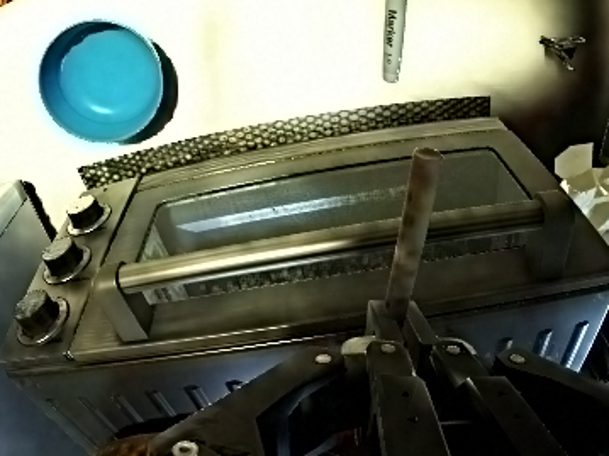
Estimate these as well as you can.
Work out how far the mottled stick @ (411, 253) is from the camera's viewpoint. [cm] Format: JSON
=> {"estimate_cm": 12.9}
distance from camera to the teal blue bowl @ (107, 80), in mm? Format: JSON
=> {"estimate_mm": 389}
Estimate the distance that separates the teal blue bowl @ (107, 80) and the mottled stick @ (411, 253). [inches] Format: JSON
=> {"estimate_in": 14.5}
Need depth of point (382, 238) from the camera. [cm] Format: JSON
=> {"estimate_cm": 22.1}
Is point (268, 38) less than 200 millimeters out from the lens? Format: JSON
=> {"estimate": false}
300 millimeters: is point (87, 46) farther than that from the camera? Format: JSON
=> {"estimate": true}
